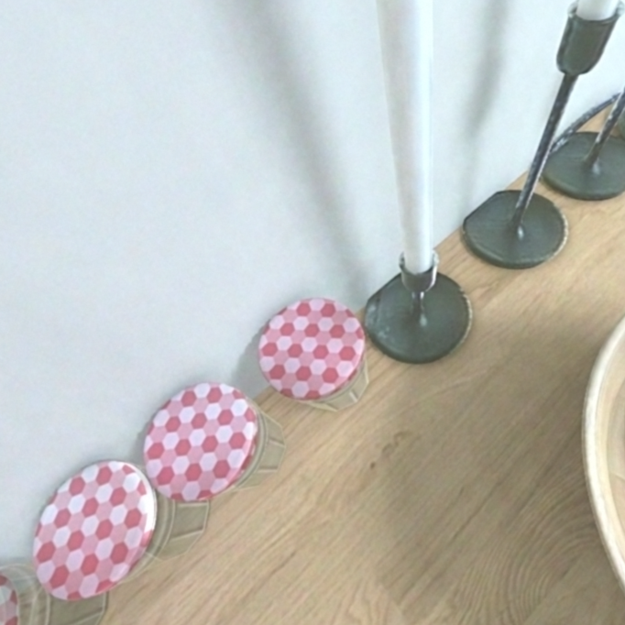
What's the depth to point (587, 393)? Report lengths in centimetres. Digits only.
17
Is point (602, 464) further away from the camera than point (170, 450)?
nope
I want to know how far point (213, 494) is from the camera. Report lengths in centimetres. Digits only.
24
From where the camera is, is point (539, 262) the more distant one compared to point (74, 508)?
yep
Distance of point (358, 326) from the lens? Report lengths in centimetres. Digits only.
26
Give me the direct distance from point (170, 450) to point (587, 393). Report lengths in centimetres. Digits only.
29
